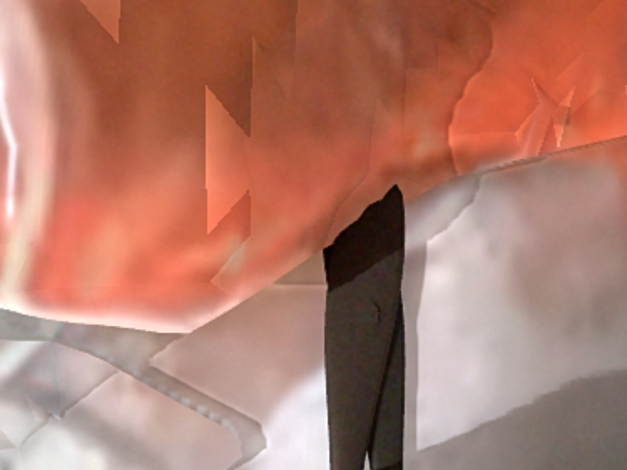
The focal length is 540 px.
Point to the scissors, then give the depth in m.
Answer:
(361, 250), 0.118 m

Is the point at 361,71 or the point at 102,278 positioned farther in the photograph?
the point at 361,71

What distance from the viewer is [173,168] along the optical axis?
0.079 m

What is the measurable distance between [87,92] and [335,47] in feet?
0.143

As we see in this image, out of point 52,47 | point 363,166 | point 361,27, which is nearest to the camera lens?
point 52,47

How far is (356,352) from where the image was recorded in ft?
0.362

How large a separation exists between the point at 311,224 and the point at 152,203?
36mm

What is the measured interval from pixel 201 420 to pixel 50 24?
3.29 inches

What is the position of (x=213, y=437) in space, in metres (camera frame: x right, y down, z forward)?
(-0.022, 0.043, 0.108)

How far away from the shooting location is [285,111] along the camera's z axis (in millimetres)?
88

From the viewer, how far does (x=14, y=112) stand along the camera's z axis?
7.0cm

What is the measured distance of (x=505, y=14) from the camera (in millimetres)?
117

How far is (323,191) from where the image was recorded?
4.16 inches

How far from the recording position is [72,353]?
11.8 centimetres

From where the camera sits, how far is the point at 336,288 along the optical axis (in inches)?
4.58

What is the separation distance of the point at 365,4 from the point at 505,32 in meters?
0.040

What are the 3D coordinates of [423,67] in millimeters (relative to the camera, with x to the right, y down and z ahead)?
(24, -38, 115)
